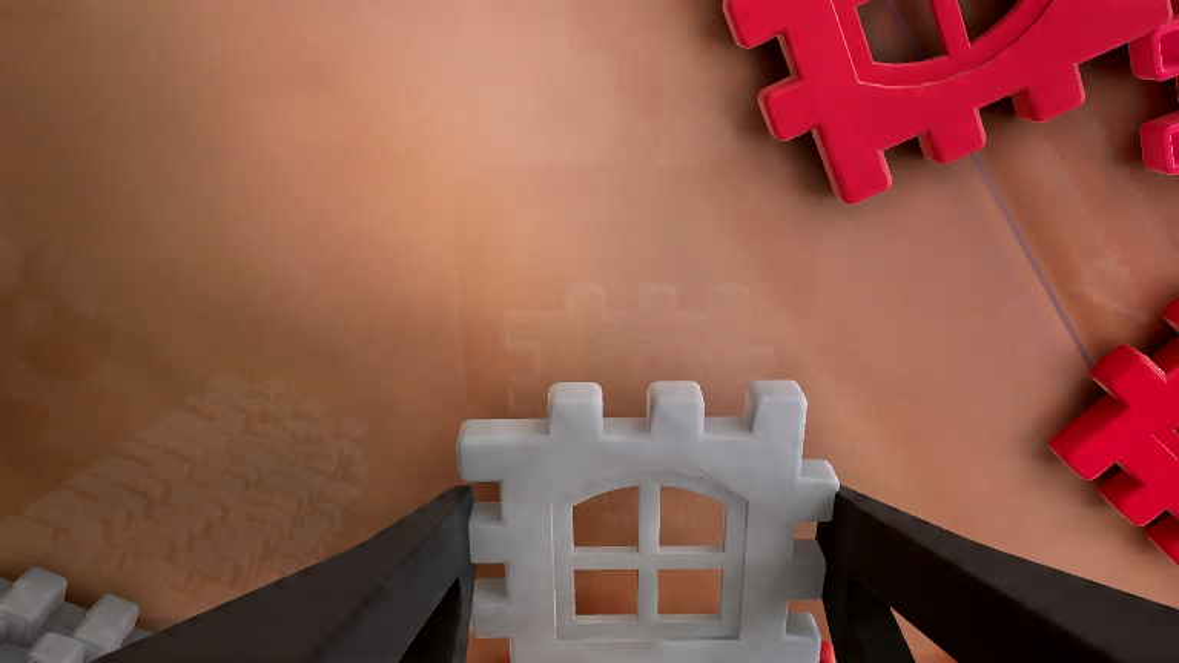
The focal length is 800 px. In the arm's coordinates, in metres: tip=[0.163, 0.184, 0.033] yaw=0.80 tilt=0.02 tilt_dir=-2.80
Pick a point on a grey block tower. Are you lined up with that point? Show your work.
Grey block tower: pixel (40, 582)
Where the gripper would land: (641, 454)
Gap right in the image ≈ -0.113 m
Gap up in the image ≈ -0.026 m
Image right, in the arm's axes = (cos(yaw), sin(yaw)) = (cos(0.80), sin(0.80)) = (0.697, 0.717)
Image up, in the arm's axes = (-sin(yaw), cos(yaw)) = (-0.717, 0.697)
Move = gap right × image right + gap up × image up = -0.113 × (0.697, 0.717) + (-0.026) × (-0.717, 0.697) = (-0.060, -0.099) m
New position = tip + move = (0.163, 0.184) + (-0.060, -0.099) = (0.103, 0.085) m
Length of the move = √((-0.060)² + (-0.099)²) = 0.116 m
Lined up (within 0.02 m)? 0.116 ≥ 0.02, so no
